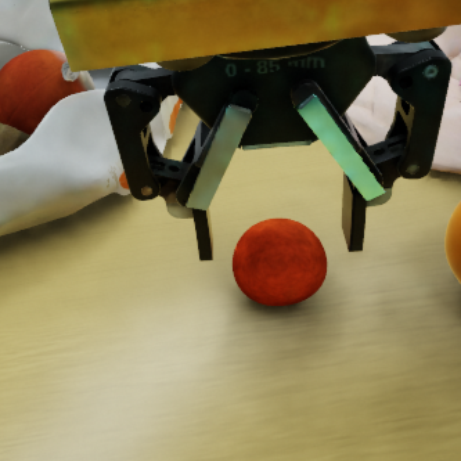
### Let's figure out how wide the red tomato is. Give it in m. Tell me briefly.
0.048 m, roughly.

